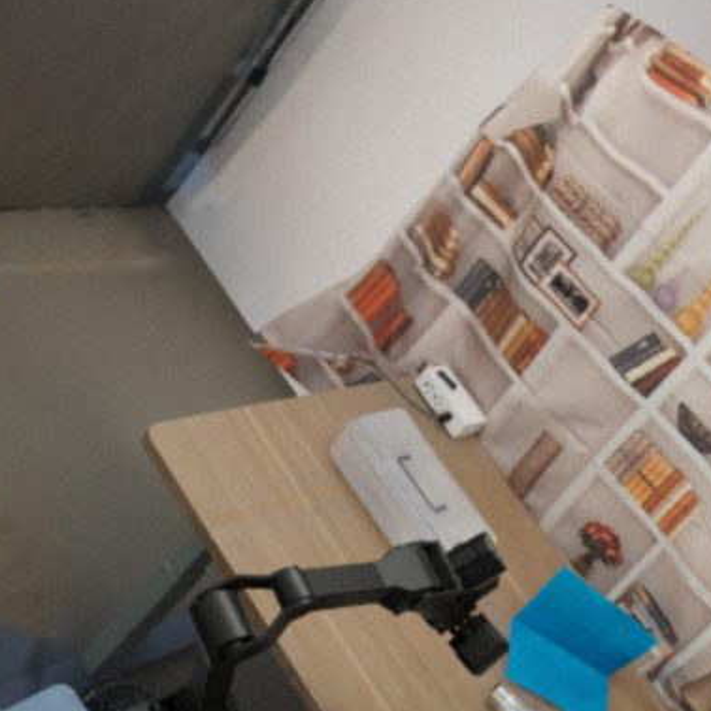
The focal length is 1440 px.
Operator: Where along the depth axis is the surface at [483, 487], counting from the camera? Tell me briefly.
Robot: 2.68 m from the camera.
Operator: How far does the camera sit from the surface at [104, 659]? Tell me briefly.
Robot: Approximately 2.93 m.
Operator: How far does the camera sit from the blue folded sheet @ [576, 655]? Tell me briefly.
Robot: Estimated at 2.50 m.
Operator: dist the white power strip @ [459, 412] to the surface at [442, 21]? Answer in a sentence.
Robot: My estimate is 1.25 m.
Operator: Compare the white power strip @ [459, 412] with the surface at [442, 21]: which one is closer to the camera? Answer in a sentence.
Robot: I'd say the white power strip @ [459, 412].
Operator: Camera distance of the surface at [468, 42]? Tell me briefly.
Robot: Close to 3.50 m.
